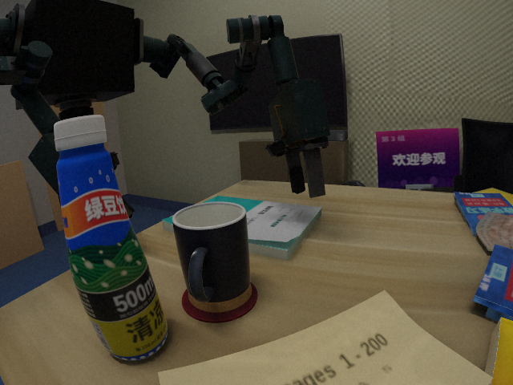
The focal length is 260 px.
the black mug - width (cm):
7.3
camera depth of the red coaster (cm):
24.9
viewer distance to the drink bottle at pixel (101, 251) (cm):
15.7
